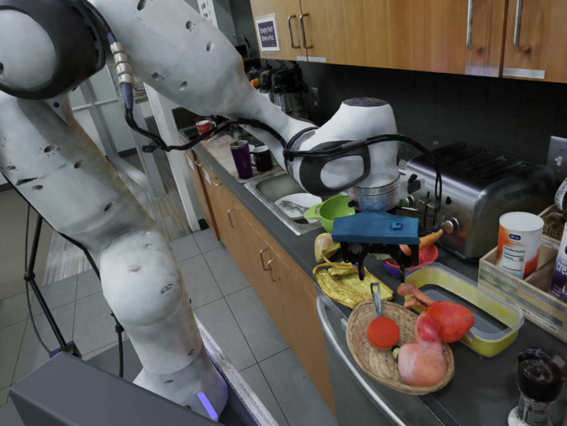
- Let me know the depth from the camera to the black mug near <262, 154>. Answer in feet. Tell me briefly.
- Roughly 5.7 feet from the viewpoint.
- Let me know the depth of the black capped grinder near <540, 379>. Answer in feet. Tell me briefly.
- Roughly 1.7 feet from the viewpoint.
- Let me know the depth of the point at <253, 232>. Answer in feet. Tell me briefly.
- Roughly 5.6 feet from the viewpoint.
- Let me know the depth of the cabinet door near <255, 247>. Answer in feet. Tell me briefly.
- Roughly 5.9 feet from the viewpoint.
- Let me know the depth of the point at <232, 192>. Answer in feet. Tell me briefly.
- Roughly 5.7 feet from the viewpoint.
